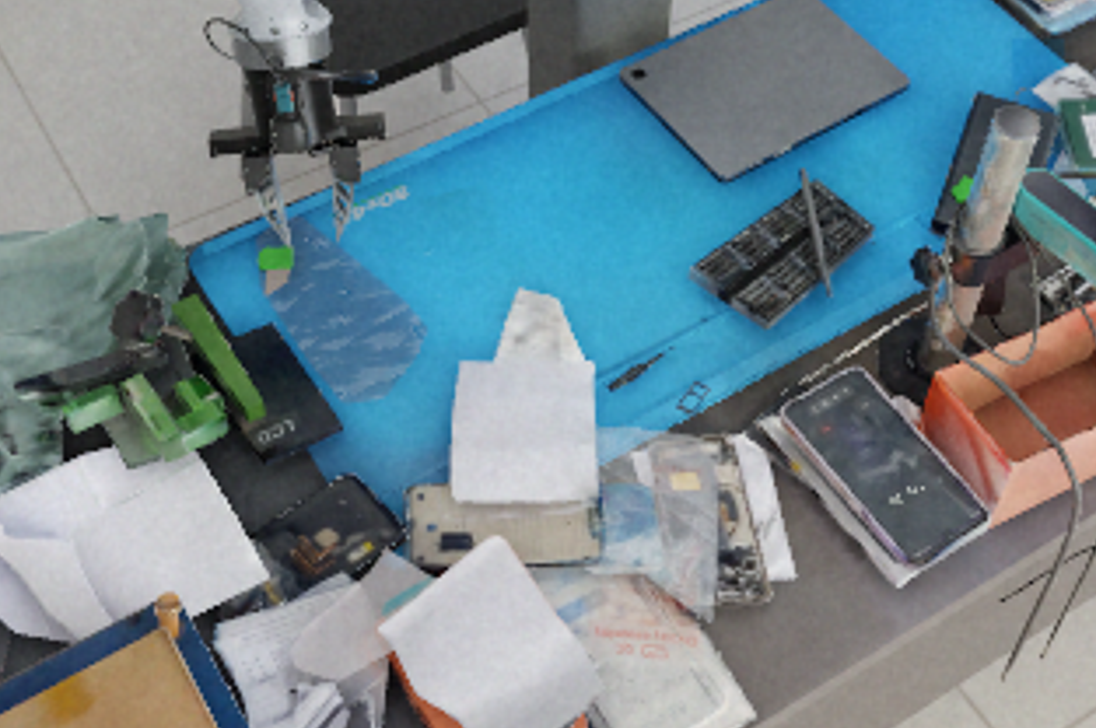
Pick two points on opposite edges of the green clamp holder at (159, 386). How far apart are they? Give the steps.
Actual span: about 13.1 cm
Edges: (73, 430), (223, 336)
Span in the image = sqrt((223 - 73)^2 + (430 - 336)^2) = 177 px
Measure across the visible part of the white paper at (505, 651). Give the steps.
Actual span: about 10.5 cm
Edges: (434, 705), (556, 614)
Span in the image = sqrt((556 - 434)^2 + (705 - 614)^2) = 152 px
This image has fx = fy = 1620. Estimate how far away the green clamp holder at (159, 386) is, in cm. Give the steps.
Depth = focal length * actual span / span in the image = 1620 * 13.1 / 177 = 119.9 cm
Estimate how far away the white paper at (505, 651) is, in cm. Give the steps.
Depth = focal length * actual span / span in the image = 1620 * 10.5 / 152 = 111.9 cm
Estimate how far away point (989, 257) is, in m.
1.201
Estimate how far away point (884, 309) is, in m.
1.377
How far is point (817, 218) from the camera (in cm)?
142.2
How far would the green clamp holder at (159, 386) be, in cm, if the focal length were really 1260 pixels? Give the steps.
Depth = focal length * actual span / span in the image = 1260 * 13.1 / 177 = 93.3 cm
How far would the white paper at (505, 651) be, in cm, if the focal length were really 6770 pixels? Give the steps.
Depth = focal length * actual span / span in the image = 6770 * 10.5 / 152 = 467.7 cm
